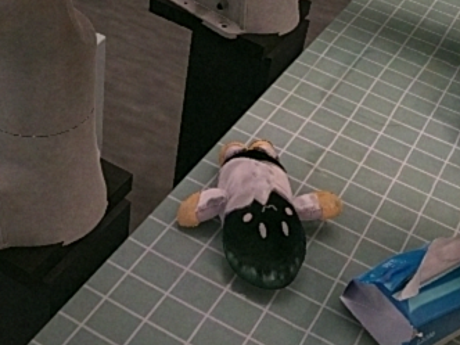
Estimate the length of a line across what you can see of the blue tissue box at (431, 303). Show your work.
Actual size ≈ 9.9 cm
Edge pixels: (400, 253), (452, 337)
Size in pixels = √((452 − 400)² + (337 − 253)²) = 99 px
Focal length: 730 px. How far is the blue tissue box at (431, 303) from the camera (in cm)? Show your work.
Distance from the camera = focal length × actual size ÷ size in pixels = 730 × 9.9 ÷ 99 = 73.0 cm
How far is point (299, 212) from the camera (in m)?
0.808
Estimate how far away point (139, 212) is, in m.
1.776
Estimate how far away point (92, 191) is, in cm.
75.9
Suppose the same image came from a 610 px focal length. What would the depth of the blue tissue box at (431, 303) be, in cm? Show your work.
Distance from the camera = focal length × actual size ÷ size in pixels = 610 × 9.9 ÷ 99 = 61.0 cm
